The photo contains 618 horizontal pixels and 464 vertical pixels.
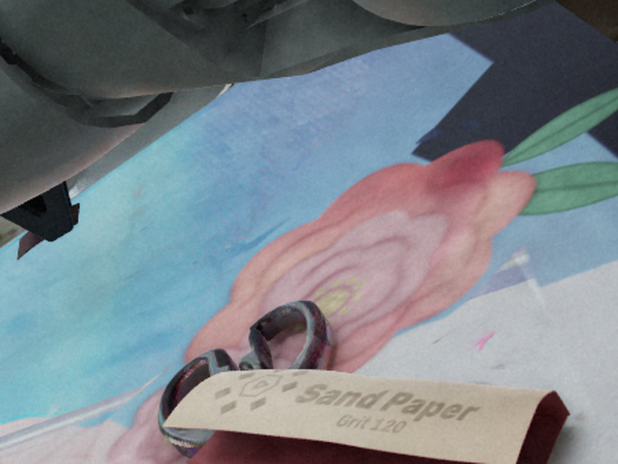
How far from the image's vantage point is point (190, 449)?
3.861 ft

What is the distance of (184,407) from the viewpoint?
3.753ft

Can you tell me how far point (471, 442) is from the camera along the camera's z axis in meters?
1.001

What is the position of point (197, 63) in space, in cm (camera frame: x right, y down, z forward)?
(-2.5, -3.7, 63.3)

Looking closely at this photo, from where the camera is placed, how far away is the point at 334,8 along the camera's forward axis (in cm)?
63.1

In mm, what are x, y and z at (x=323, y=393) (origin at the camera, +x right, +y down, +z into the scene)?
(6, 62, 1090)

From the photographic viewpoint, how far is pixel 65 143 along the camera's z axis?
65.2 centimetres

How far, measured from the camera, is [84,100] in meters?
0.718

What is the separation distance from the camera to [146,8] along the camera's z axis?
619 millimetres

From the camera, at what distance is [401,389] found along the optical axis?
106.5 centimetres

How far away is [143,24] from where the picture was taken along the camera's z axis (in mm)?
621

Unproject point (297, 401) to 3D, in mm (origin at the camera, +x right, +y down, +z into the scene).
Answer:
(-4, 65, 1094)
